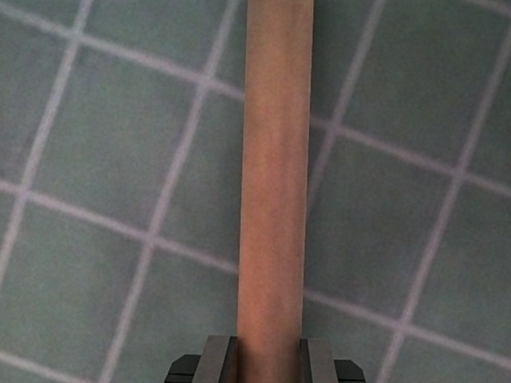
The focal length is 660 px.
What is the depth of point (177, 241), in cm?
18.6
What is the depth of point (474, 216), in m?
0.188
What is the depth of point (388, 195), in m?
0.187
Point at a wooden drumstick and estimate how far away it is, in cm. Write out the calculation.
Position in the image: (273, 44)
Opposite edges: (239, 257), (304, 259)
Size in pixels = √((304 - 239)² + (259 - 257)²) = 65 px
Physical size ≈ 1.5 cm
Depth = focal length · physical size / size in pixels = 660 · 1.5 / 65 = 15.2 cm
